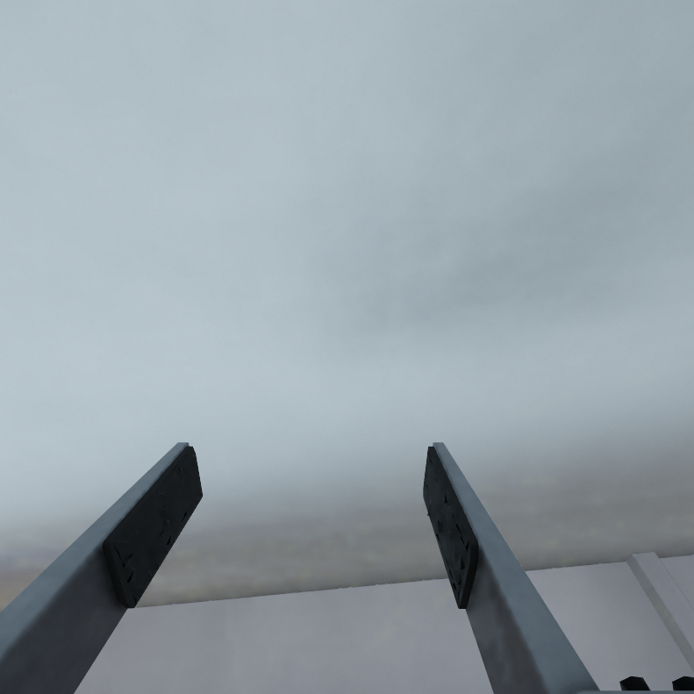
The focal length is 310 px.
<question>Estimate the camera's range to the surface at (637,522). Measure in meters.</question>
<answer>0.405 m</answer>
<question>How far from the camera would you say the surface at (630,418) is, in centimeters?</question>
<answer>26.8 cm</answer>
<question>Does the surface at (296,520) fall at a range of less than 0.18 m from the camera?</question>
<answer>no</answer>
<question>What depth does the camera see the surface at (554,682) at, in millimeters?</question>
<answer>44 mm</answer>
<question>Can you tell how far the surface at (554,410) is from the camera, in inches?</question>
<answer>10.2 in</answer>
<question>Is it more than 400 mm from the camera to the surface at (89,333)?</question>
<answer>no</answer>
